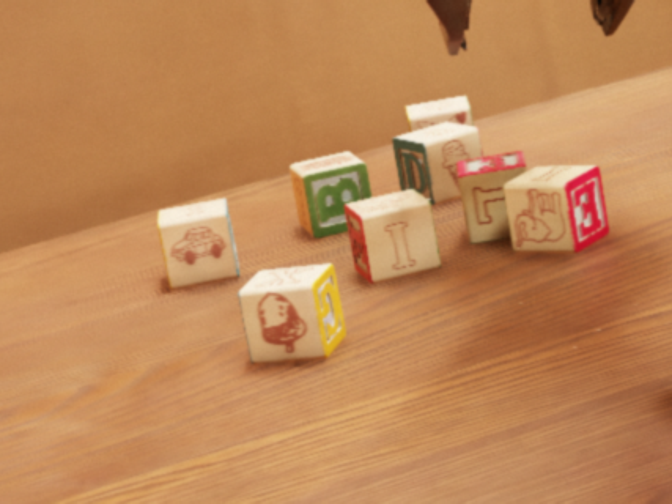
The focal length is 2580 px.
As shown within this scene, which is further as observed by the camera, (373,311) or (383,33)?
(383,33)

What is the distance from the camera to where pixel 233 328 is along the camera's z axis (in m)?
1.043

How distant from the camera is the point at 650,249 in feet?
3.432

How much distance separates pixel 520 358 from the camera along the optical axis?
93.6 cm

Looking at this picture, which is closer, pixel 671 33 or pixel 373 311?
pixel 373 311

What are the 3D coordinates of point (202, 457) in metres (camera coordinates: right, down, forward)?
(-0.046, 0.071, 0.891)

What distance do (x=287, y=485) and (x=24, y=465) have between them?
11.9cm

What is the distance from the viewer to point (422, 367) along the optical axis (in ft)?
3.104

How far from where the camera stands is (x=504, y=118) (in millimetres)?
1339

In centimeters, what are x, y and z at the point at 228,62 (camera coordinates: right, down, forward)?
(-5.4, -9.5, 129.3)

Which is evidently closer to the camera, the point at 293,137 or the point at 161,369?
the point at 161,369

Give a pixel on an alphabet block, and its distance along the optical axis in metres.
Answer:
(329, 188), 1.156 metres

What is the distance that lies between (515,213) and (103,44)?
0.938 ft

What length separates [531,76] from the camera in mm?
1363

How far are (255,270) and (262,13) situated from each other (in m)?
0.210

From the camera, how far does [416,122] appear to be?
1.235 metres

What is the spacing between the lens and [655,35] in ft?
4.564

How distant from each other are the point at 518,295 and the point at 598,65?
1.272 ft
